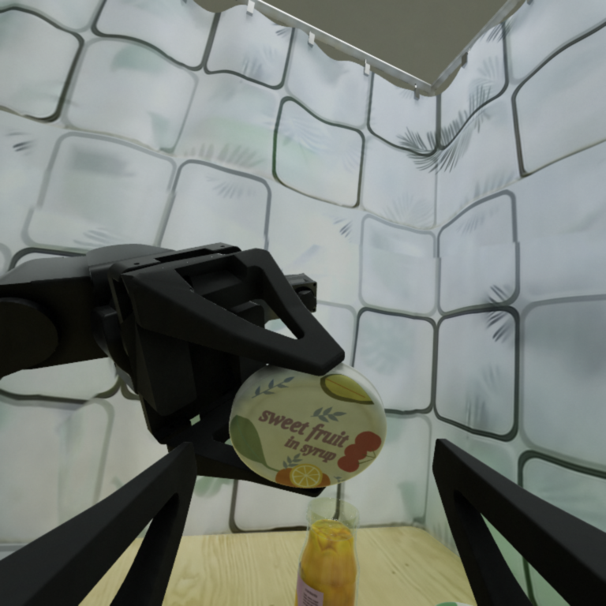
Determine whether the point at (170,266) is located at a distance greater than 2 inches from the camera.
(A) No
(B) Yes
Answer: B
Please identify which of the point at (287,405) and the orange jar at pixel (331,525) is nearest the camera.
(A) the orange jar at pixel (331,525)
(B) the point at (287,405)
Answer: B
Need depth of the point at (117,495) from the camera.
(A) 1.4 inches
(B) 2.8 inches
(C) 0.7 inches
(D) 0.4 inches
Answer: B
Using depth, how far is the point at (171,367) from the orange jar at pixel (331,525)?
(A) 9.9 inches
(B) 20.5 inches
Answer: A
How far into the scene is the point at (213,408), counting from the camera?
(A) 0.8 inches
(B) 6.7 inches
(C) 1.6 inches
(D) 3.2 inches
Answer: B
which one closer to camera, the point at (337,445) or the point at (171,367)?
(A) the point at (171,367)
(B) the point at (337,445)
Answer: B
